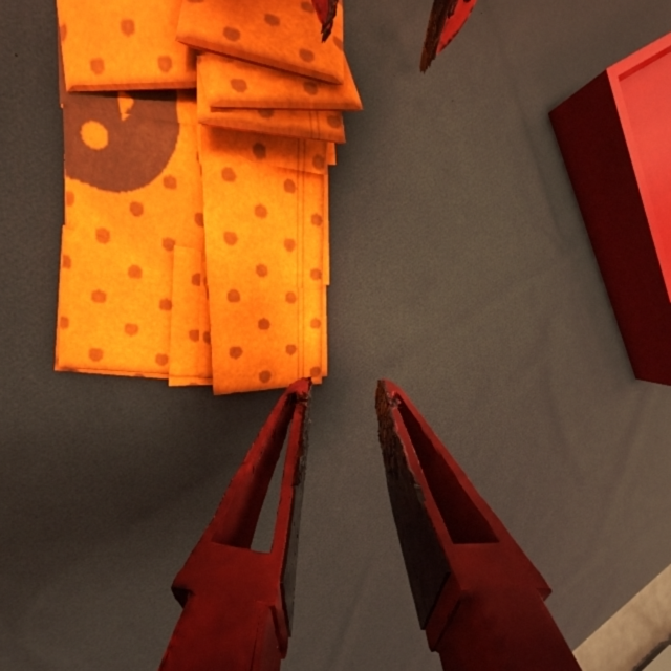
The photo places point 639,438 at a depth of 11 inches.
Point 160,528 appears at a camera distance of 7 inches.
From where the picture was taken, point 61,199 is about 6 inches away.
